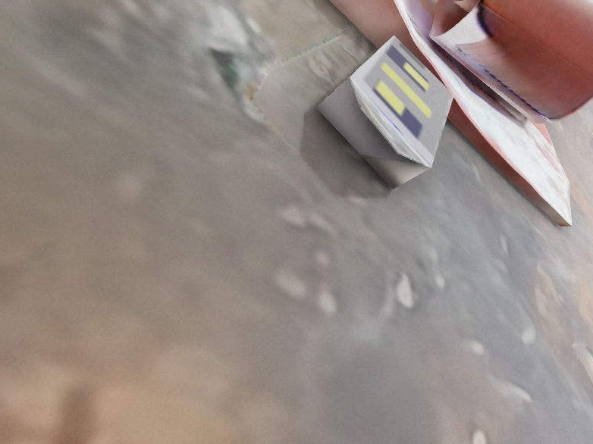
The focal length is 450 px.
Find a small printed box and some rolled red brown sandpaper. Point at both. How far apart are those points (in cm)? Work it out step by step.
Small printed box: at (402, 136), depth ≈ 17.9 cm
Rolled red brown sandpaper: at (519, 41), depth ≈ 23.5 cm
Gap in the image plane ≈ 9.8 cm
Depth gap = 23.5 - 17.9 = 5.6 cm
Total distance = sqrt(gap in the image plane^2 + depth gap^2) = sqrt(9.8^2 + 5.6^2) = 11.3 cm
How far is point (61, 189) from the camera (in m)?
0.12
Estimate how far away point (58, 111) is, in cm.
12.6
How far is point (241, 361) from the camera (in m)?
0.13
